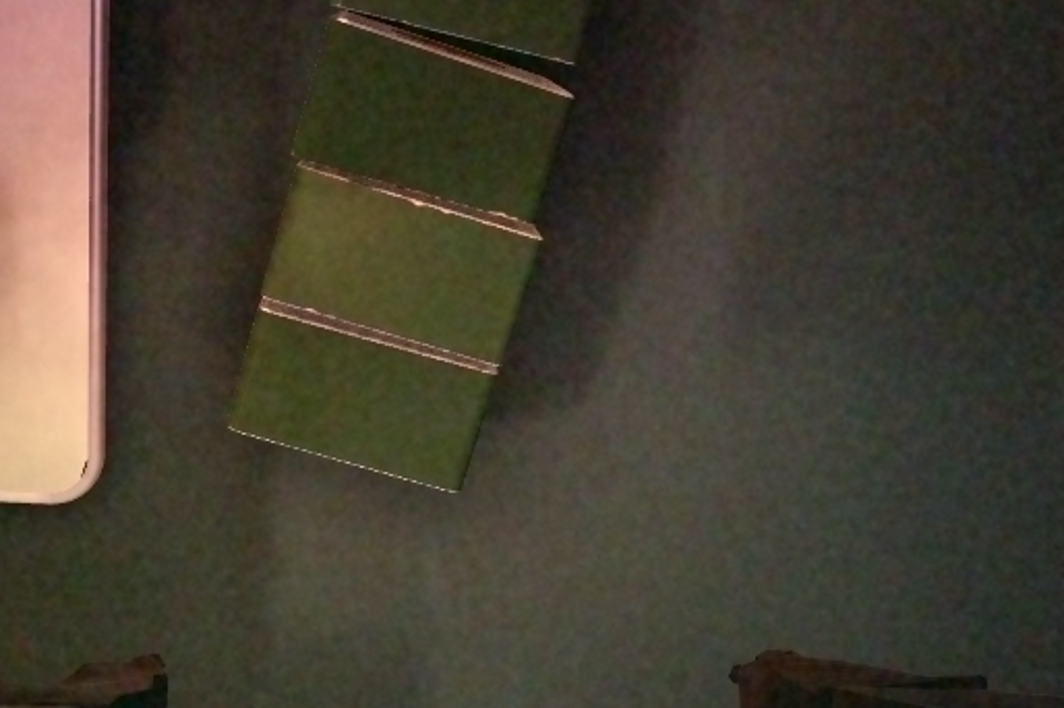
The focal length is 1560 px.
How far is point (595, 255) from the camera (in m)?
0.268
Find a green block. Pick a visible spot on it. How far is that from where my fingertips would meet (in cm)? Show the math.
Where the fingertips would meet: at (448, 696), depth ≈ 15.9 cm
Green block: at (392, 137), depth ≈ 22.6 cm
Ahead = object depth - fingertip depth = 22.6 - 15.9 = 6.7 cm
Right of the fingertips ≈ -0.6 cm
Down from the fingertips ≈ -7.0 cm
Total distance = √(ahead² + right² + down²) = √(6.7² + (-0.6)² + (-7.0)²) = 9.7 cm
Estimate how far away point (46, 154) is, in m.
0.257
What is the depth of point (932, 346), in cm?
27.3
